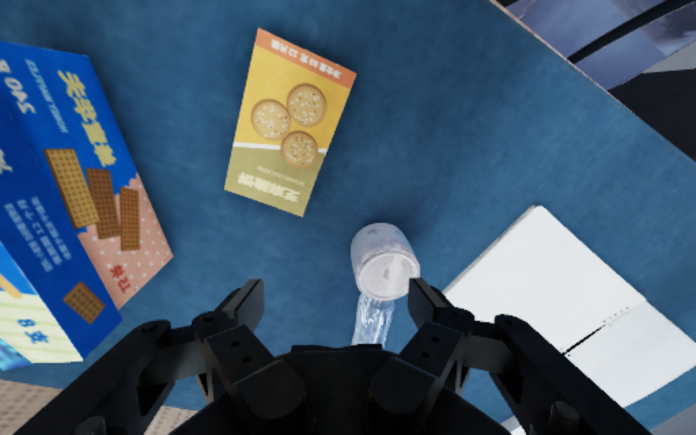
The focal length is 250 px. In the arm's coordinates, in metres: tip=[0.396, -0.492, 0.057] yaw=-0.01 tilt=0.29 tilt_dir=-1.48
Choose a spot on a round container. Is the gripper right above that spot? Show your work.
Round container: pixel (388, 275)
Where the gripper would land: (332, 198)
Gap right in the image ~ 0.059 m
Gap up in the image ~ -0.065 m
Image right, in the arm's axes = (cos(yaw), sin(yaw)) = (cos(-0.01), sin(-0.01)) = (1.000, -0.010)
Image up, in the arm's axes = (-sin(yaw), cos(yaw)) = (0.010, 1.000)
Move = gap right * image right + gap up * image up = 0.059 * (1.000, -0.010) + (-0.065) * (0.010, 1.000) = (0.058, -0.066) m
New position = tip + move = (0.396, -0.492) + (0.058, -0.066) = (0.454, -0.558) m
Length of the move = sqrt(0.058**2 + (-0.066)**2) = 0.088 m
Lined up (within 0.02 m)? 0.088 >= 0.02, so no
